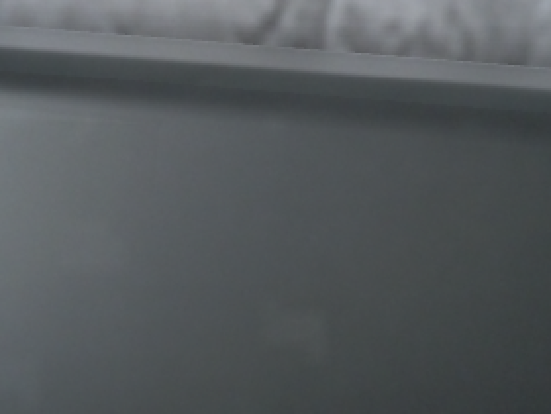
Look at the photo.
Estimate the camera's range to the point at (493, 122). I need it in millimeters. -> 67 millimeters
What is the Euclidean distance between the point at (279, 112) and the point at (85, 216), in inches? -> 0.6 inches
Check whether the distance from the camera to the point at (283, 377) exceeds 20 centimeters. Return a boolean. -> False
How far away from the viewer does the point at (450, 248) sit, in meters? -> 0.069 meters
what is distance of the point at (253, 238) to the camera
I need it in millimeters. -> 69 millimeters
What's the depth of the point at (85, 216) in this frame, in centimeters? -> 6.9 centimeters
